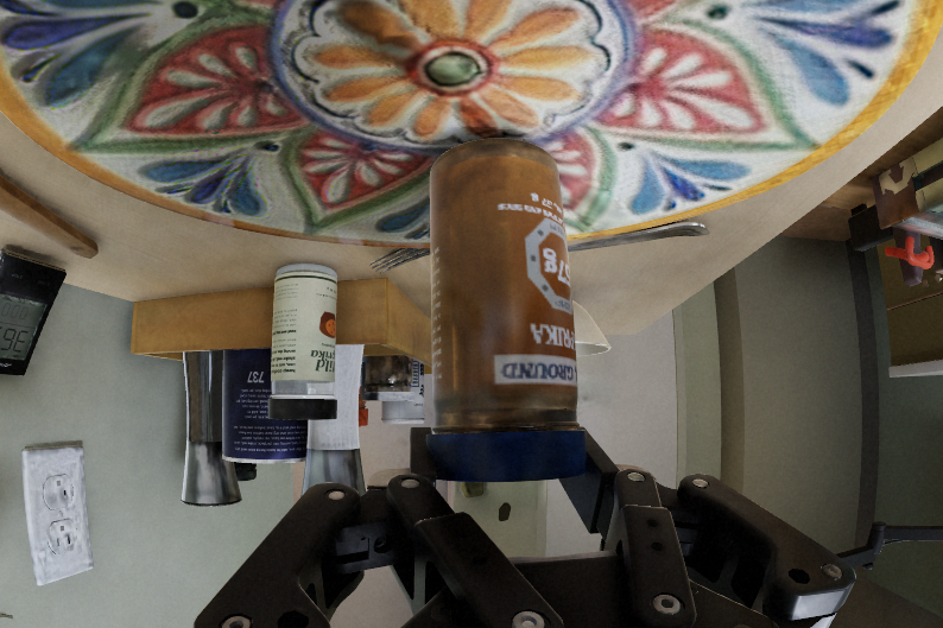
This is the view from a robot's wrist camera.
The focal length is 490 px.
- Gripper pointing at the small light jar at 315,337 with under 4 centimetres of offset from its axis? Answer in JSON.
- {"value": false}
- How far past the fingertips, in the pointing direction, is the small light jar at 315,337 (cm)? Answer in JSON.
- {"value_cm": 16.9}
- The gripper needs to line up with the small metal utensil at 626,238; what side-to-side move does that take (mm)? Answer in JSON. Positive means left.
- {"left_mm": -92}
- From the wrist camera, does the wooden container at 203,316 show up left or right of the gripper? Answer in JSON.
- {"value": "left"}
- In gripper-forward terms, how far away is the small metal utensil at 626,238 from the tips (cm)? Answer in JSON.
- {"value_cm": 10.4}
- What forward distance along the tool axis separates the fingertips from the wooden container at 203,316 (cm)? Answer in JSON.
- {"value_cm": 25.3}
